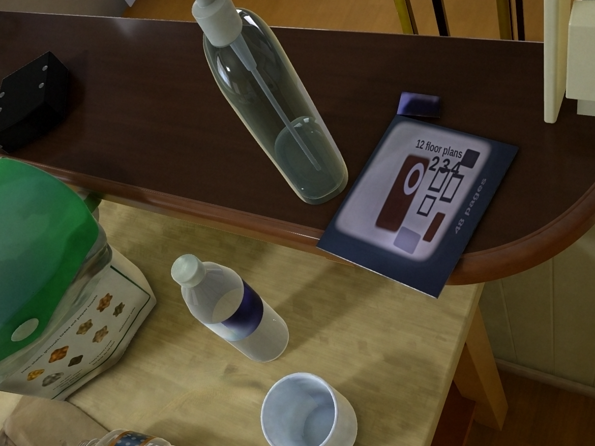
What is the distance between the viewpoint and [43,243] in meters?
0.654

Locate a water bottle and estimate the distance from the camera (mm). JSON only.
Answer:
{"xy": [258, 328], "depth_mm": 670}

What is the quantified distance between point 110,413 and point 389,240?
450 mm

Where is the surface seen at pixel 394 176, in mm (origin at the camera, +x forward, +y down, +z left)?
(607, -46, -96)

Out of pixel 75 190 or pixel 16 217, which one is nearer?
pixel 16 217

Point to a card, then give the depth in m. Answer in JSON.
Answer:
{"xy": [423, 106], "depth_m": 0.636}

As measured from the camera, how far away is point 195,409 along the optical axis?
74.7cm

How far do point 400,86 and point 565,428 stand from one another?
1078mm

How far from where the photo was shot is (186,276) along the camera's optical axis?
0.579 meters

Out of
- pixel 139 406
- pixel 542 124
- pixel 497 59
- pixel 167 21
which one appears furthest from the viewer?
pixel 167 21

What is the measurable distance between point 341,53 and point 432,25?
151.9 cm

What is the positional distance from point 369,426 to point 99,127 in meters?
0.505

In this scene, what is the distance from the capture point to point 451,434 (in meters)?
1.227

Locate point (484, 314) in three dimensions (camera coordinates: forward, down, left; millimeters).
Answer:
(1212, 181, -369)

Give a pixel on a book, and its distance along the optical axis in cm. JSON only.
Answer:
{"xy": [430, 188], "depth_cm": 58.7}

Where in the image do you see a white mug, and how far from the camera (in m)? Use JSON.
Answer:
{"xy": [324, 420], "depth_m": 0.679}

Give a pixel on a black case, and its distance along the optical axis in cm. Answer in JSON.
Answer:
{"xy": [42, 105], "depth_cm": 80.8}

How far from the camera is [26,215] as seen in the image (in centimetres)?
67.4

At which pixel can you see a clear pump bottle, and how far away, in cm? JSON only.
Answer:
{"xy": [249, 81], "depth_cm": 47.8}

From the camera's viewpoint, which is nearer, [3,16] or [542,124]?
[542,124]

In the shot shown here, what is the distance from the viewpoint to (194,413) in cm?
74.5

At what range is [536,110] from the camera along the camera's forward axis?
0.590 meters

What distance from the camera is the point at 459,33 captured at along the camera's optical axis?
204.0 centimetres
